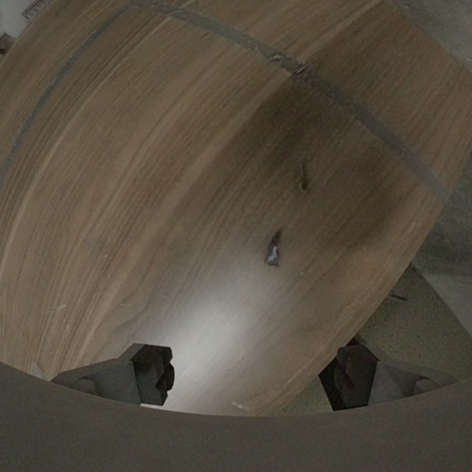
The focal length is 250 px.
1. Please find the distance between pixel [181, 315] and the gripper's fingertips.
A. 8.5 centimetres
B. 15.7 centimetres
B.
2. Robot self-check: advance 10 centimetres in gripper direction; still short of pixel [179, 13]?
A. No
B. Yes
B.
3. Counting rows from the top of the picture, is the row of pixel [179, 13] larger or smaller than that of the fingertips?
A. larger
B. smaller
B.
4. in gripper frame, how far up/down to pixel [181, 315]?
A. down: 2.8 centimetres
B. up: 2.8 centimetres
A.
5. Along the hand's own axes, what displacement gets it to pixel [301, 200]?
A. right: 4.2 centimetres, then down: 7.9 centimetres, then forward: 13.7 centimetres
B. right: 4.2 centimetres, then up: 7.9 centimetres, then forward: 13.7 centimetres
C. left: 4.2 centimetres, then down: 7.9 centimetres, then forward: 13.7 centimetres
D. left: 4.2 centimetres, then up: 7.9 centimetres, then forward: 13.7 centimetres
B.
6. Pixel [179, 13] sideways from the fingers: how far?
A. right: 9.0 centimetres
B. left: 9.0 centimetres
B.
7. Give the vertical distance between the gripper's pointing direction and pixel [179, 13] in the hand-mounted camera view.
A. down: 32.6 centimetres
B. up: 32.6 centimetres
B.
